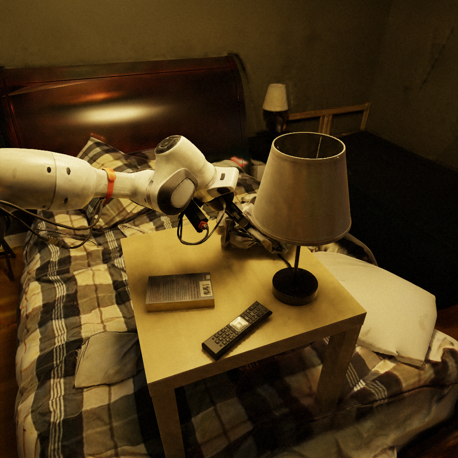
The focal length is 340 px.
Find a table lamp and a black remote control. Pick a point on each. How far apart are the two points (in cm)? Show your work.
Table lamp: at (310, 201), depth ≈ 66.7 cm
Black remote control: at (242, 328), depth ≈ 78.9 cm
Offset in the image plane ≈ 30.8 cm
Depth offset = 78.9 - 66.7 = 12.2 cm
Straight-line distance = √(offset in the image plane² + depth offset²) = √(30.8² + 12.2²) = 33.1 cm
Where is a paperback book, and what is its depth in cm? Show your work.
Pixel: (184, 286)
Opposite edges: (146, 294), (212, 289)
Span in the image = √((212 - 146)² + (294 - 289)²) = 66 px
Physical span ≈ 17.0 cm
Distance = focal length · physical span / span in the image = 340 · 17.0 / 66 = 87.6 cm
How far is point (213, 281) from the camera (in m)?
0.96
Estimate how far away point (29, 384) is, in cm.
117.0
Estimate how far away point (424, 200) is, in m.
2.31
